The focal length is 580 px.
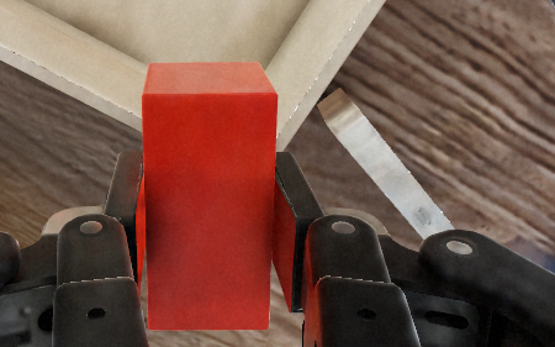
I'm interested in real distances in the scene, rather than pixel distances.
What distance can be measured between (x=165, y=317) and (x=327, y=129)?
0.140 meters

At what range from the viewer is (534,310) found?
0.095 m

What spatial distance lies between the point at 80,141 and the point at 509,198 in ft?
0.645

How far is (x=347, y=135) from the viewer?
8.42 inches

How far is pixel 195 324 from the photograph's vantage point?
143 mm

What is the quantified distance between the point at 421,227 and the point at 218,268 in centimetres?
12.9

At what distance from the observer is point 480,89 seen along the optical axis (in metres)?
0.263

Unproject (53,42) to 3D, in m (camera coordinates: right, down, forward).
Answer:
(-0.078, -0.045, 0.189)

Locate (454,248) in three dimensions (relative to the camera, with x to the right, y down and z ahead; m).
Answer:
(0.029, 0.012, 0.107)

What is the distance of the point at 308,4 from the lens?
224mm

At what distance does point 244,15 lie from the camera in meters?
0.224

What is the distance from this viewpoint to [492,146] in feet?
0.908

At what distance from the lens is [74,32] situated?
0.210 m
